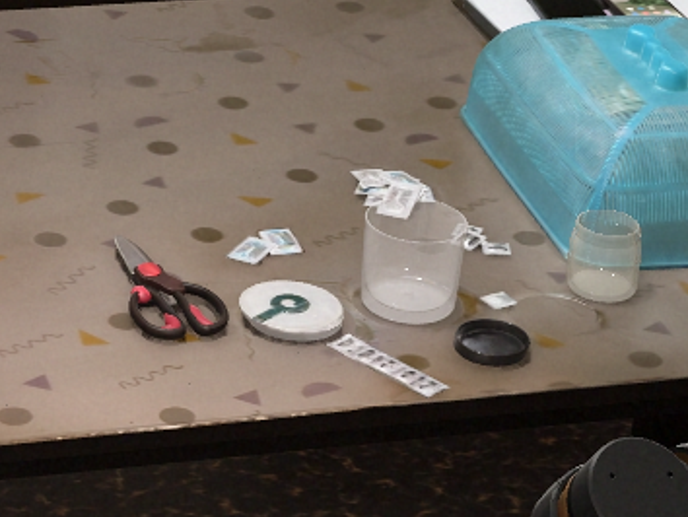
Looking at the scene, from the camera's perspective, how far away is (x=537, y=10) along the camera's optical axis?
4.188m

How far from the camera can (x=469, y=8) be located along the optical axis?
13.866ft

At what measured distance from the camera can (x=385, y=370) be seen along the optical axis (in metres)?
3.467

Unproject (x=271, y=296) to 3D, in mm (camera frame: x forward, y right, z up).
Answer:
(3549, -70, -36)

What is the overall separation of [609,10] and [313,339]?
857mm

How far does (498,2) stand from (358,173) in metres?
0.461

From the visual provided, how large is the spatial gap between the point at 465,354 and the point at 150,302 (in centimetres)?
30.5

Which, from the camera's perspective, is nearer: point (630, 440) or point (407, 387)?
point (630, 440)

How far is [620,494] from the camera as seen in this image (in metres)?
2.509

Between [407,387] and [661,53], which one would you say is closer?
[407,387]

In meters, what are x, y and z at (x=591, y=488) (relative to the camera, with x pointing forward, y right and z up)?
(2.502, 0.167, -0.155)

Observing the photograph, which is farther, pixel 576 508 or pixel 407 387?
pixel 407 387

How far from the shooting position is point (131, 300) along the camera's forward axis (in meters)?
3.521

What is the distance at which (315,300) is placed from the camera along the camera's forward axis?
139.73 inches

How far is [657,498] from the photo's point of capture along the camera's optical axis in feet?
8.264

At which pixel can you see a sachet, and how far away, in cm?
(251,253), 365.0 cm

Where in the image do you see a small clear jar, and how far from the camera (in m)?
(619, 257), 3.607 m

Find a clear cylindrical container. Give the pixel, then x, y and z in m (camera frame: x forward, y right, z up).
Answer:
(405, 243), at (3.512, 0.058, 0.014)

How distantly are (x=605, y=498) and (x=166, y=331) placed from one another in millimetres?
1039

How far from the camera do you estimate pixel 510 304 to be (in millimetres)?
3606
